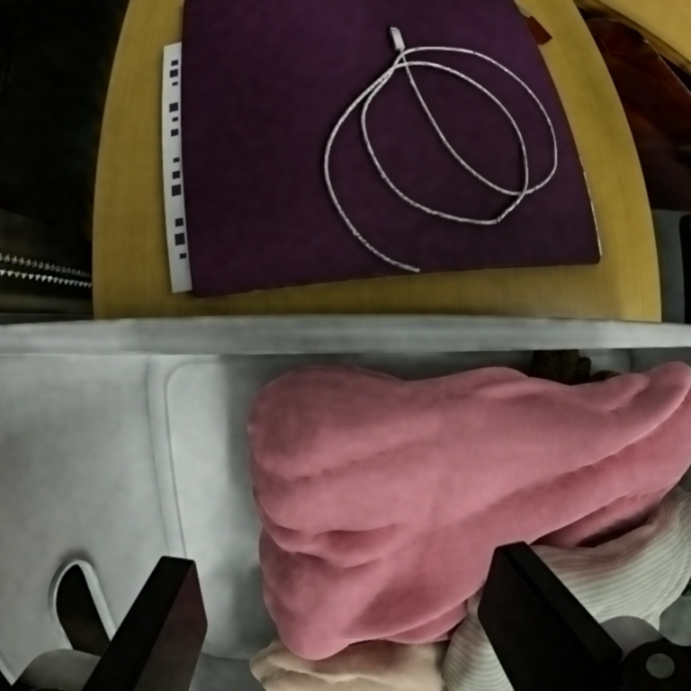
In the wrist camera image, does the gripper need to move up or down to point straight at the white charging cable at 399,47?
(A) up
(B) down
(A)
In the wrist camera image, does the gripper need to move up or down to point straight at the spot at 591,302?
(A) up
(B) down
(A)
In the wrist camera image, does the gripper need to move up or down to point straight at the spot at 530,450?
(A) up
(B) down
(A)
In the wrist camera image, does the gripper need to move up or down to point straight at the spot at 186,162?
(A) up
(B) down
(A)
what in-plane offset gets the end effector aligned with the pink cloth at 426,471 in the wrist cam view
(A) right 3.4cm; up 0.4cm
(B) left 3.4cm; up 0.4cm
(A)
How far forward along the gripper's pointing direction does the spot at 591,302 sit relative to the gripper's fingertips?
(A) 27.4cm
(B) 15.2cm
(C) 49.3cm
(B)
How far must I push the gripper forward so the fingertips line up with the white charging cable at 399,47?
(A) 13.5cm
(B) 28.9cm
(A)
